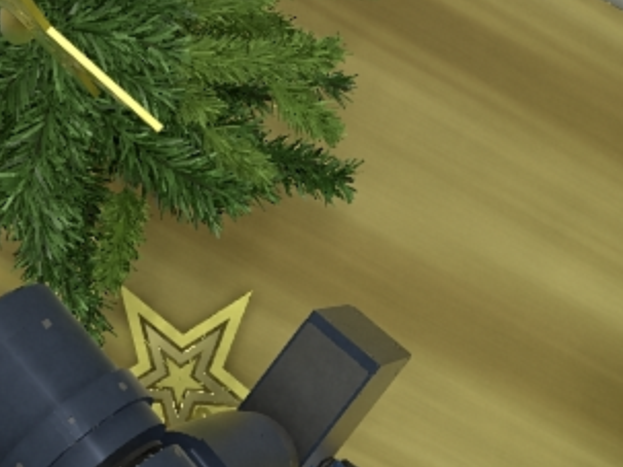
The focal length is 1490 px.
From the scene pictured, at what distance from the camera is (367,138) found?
3.395 ft

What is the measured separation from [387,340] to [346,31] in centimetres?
31.9

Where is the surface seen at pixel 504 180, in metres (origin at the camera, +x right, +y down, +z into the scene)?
(0.135, -0.038, 1.053)

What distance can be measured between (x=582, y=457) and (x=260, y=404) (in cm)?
40.1

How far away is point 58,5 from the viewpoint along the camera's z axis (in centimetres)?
68.2

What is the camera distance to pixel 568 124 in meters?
1.060

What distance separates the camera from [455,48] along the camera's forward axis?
3.426 ft

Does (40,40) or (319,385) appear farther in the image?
(319,385)

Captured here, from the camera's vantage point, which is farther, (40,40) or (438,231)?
(438,231)

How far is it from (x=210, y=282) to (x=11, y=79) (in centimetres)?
35.5

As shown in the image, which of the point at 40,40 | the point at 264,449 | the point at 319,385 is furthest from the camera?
the point at 319,385

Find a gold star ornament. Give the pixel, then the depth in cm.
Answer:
[206,344], 101.0 cm

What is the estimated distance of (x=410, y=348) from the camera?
3.423 feet

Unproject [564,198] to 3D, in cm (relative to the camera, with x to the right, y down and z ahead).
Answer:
(17.8, -2.5, 106.0)

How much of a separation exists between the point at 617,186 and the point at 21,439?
60.1cm

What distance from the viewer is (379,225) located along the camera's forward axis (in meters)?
1.038

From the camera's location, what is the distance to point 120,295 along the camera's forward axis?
3.306ft

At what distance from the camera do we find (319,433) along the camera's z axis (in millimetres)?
728
